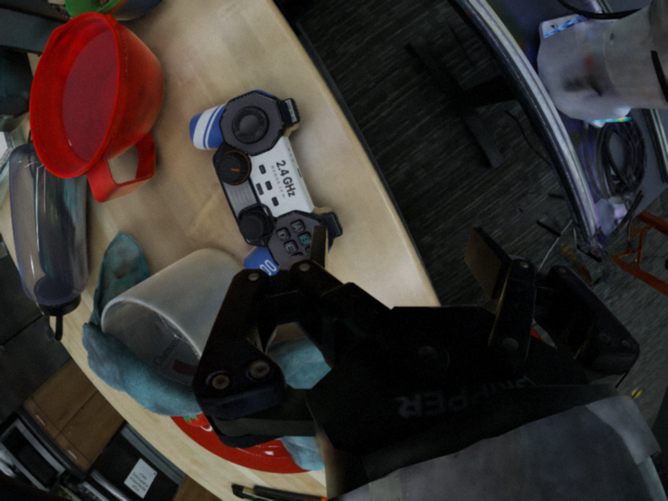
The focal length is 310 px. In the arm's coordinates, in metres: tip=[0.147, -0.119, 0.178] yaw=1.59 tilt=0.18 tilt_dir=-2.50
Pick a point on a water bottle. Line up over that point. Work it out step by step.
Water bottle: at (44, 267)
Where the gripper would land: (387, 202)
Gap right in the picture ~ -0.339 m
Gap up in the picture ~ -0.043 m
Picture right, in the arm's axes = (cos(yaw), sin(yaw)) = (cos(1.59), sin(1.59)) = (-0.019, 1.000)
Picture up, in the arm's axes = (-sin(yaw), cos(yaw)) = (-1.000, -0.019)
Move = gap right * picture right + gap up * picture up = -0.339 * (-0.019, 1.000) + (-0.043) * (-1.000, -0.019) = (0.049, -0.338) m
New position = tip + move = (0.147, -0.119) + (0.049, -0.338) = (0.196, -0.457) m
Length of the move = sqrt(0.049**2 + (-0.338)**2) = 0.342 m
Lined up to begin with (within 0.02 m)? 0.342 >= 0.02, so no
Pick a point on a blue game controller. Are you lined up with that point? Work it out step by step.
Blue game controller: at (258, 167)
Where the gripper would land: (387, 202)
Gap right in the picture ~ -0.093 m
Gap up in the picture ~ 0.032 m
Picture right, in the arm's axes = (cos(yaw), sin(yaw)) = (cos(1.59), sin(1.59)) = (-0.019, 1.000)
Picture up, in the arm's axes = (-sin(yaw), cos(yaw)) = (-1.000, -0.019)
Move = gap right * picture right + gap up * picture up = -0.093 * (-0.019, 1.000) + 0.032 * (-1.000, -0.019) = (-0.030, -0.094) m
New position = tip + move = (0.147, -0.119) + (-0.030, -0.094) = (0.117, -0.213) m
Length of the move = sqrt((-0.030)**2 + (-0.094)**2) = 0.099 m
Lined up (within 0.02 m)? 0.099 >= 0.02, so no
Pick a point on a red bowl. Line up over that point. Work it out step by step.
Red bowl: at (79, 72)
Where the gripper would land: (387, 202)
Gap right in the picture ~ -0.282 m
Gap up in the picture ~ 0.143 m
Picture right, in the arm's axes = (cos(yaw), sin(yaw)) = (cos(1.59), sin(1.59)) = (-0.019, 1.000)
Picture up, in the arm's axes = (-sin(yaw), cos(yaw)) = (-1.000, -0.019)
Move = gap right * picture right + gap up * picture up = -0.282 * (-0.019, 1.000) + 0.143 * (-1.000, -0.019) = (-0.138, -0.285) m
New position = tip + move = (0.147, -0.119) + (-0.138, -0.285) = (0.009, -0.404) m
Length of the move = sqrt((-0.138)**2 + (-0.285)**2) = 0.317 m
Lined up to begin with (within 0.02 m)? 0.317 >= 0.02, so no
